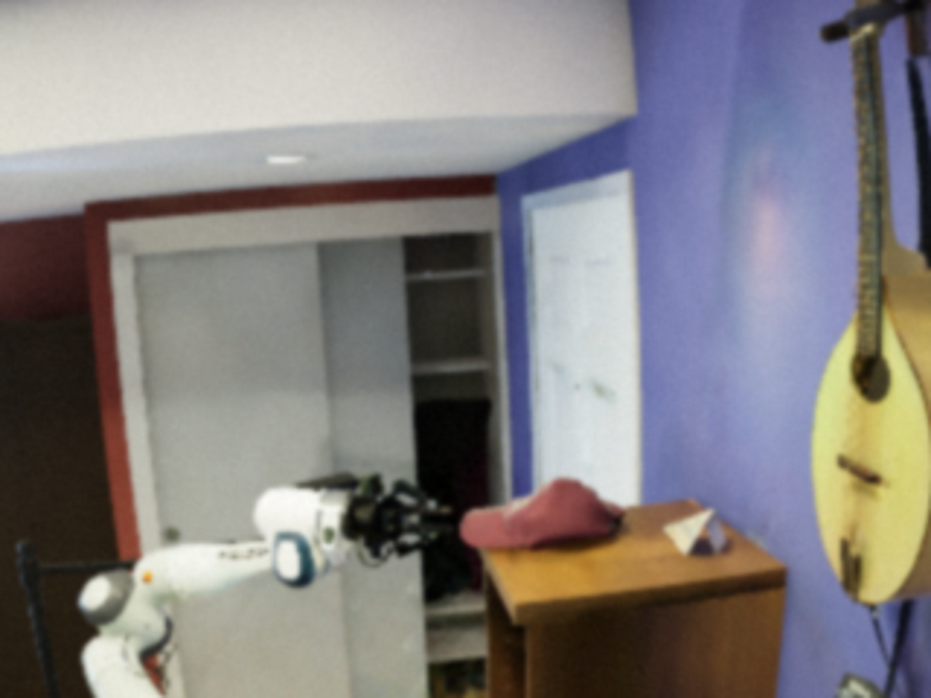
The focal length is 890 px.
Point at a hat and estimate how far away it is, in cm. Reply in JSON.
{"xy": [580, 513], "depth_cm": 133.3}
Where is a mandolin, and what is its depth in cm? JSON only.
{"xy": [906, 359], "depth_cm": 72.0}
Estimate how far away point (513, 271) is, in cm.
305.7
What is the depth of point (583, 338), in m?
2.255
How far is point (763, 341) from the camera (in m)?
1.245
